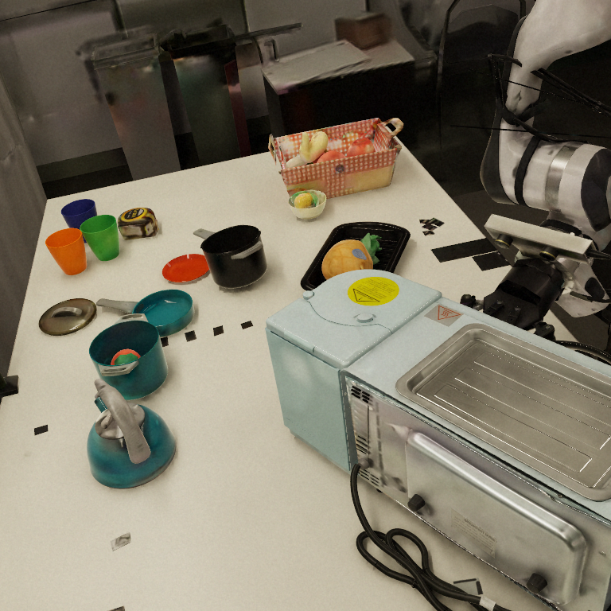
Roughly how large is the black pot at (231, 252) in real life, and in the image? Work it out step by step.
Actual size: about 10.9 cm
Edges: (206, 260), (264, 248)
Size in the image = sqrt((264 - 206)^2 + (260 - 248)^2) = 59 px
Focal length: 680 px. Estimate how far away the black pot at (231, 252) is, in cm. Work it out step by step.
Depth = focal length * actual size / size in the image = 680 * 10.9 / 59 = 125.6 cm
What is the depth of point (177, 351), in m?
1.168
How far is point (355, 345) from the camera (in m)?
0.780
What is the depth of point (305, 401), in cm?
86.4
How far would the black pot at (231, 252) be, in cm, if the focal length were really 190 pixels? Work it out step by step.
Depth = focal length * actual size / size in the image = 190 * 10.9 / 59 = 35.1 cm
